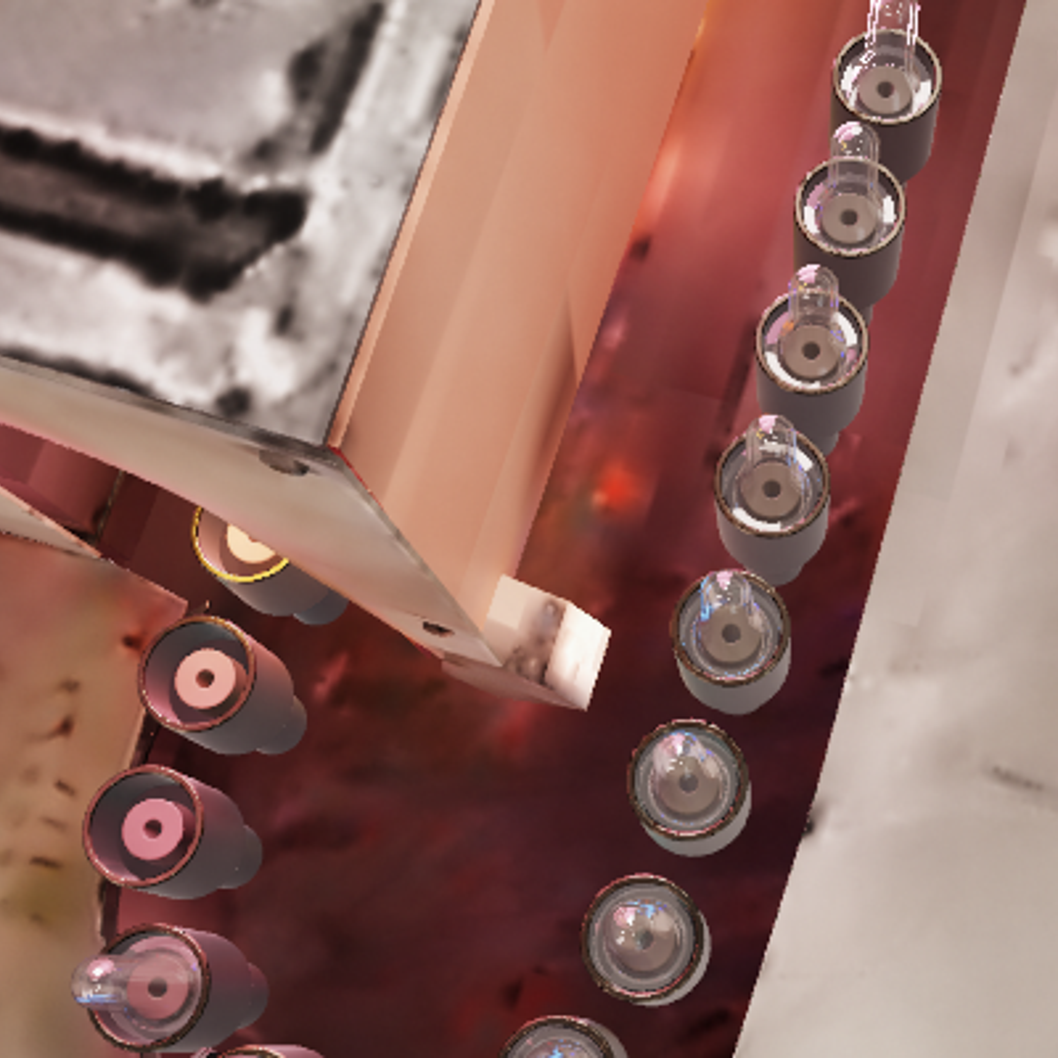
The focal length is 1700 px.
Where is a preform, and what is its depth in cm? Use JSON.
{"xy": [773, 458], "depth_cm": 52.1}
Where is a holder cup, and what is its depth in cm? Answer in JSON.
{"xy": [805, 408], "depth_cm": 58.3}
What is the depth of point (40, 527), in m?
0.57
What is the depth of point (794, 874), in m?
0.59
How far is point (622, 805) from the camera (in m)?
0.64
